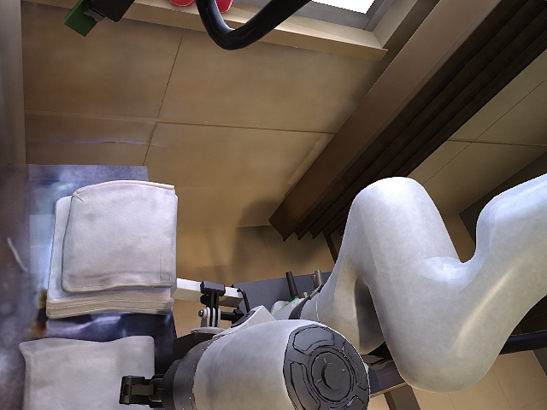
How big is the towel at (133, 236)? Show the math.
Physical size ~ 16.5 cm
Opposite edges: (64, 235), (175, 238)
Size in the image = sqrt((175 - 64)**2 + (238 - 235)**2) = 111 px
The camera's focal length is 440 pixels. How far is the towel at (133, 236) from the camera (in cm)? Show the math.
Distance from the camera = focal length * physical size / size in the image = 440 * 16.5 / 111 = 65.4 cm
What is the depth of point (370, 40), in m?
1.089
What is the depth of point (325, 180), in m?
1.390
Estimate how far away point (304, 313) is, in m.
0.648
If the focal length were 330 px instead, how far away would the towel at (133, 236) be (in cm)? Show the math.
Distance from the camera = focal length * physical size / size in the image = 330 * 16.5 / 111 = 49.1 cm
